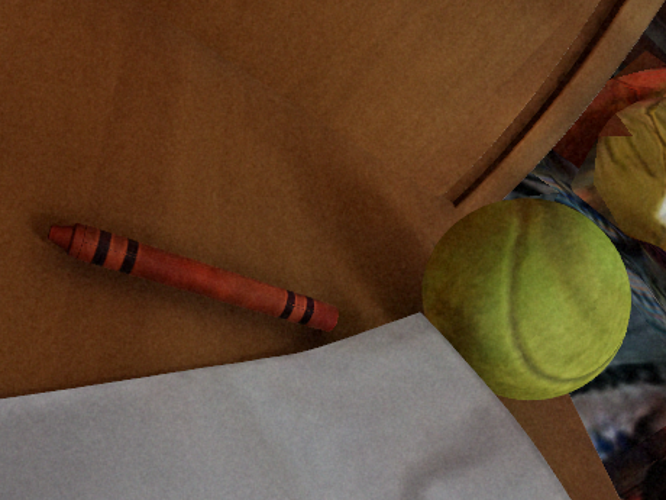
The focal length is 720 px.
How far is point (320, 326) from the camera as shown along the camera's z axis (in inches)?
7.47

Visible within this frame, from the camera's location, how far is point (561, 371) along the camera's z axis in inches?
8.00

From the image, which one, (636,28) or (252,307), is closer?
(252,307)

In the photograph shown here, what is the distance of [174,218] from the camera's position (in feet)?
0.608

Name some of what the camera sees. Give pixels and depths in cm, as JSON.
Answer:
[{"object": "yellow-green tennis ball", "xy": [510, 294], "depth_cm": 19.9}]

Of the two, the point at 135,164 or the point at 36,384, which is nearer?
the point at 36,384

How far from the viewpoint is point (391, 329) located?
19.3 centimetres

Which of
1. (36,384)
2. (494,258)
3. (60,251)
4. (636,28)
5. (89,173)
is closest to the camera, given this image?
(36,384)

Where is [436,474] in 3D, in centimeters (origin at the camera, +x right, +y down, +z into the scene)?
(2.3, 5.1, 16.5)

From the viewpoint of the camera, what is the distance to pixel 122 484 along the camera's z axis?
4.70 inches

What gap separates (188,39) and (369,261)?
11.2cm

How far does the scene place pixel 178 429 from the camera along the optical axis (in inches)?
5.34

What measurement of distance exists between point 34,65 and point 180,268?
77 mm

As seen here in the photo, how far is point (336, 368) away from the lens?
176 mm

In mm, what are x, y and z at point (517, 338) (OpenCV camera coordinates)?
(51, 24, 200)

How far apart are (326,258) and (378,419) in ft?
0.224

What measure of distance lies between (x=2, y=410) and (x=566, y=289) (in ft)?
0.471

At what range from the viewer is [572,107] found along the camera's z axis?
32.2cm
